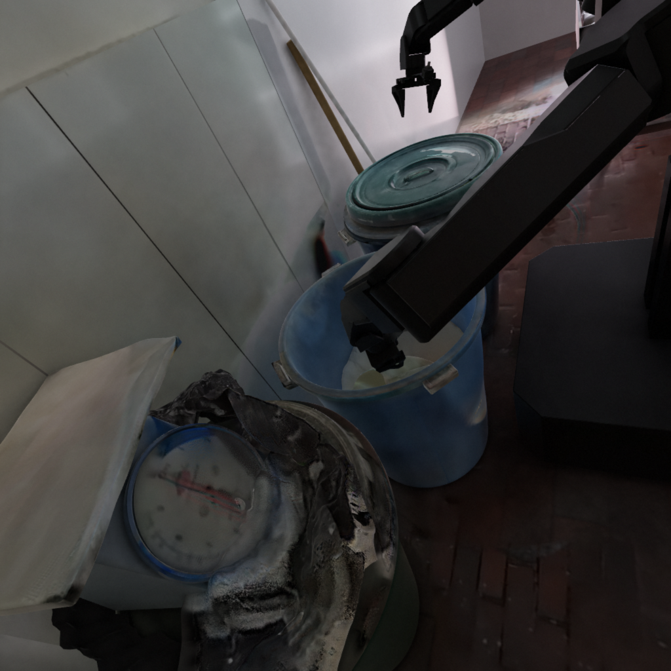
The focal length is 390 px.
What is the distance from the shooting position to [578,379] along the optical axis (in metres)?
0.86

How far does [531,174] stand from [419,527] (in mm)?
899

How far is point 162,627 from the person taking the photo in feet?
1.74

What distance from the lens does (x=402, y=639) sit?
0.75m

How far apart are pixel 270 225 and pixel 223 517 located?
0.76 meters

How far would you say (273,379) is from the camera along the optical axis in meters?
1.07

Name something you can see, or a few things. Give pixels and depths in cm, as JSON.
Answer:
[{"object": "weighing scale", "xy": [74, 489], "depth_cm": 38.9}, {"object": "round bucket lid", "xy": [421, 175], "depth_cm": 110.2}, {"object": "white broom", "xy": [314, 69], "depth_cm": 111.3}]

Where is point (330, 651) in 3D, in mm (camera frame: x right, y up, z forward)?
(-6, -354, 435)

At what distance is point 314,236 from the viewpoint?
1223 millimetres

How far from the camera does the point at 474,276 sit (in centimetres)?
41.3

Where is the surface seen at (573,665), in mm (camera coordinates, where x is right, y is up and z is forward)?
(451, -626, 735)

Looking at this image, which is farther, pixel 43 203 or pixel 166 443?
pixel 43 203

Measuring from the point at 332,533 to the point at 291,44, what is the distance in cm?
122.6

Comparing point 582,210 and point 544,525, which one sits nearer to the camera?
point 544,525

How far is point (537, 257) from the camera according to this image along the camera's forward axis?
1172mm

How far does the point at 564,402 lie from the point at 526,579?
15.71 inches

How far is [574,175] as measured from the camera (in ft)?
1.32
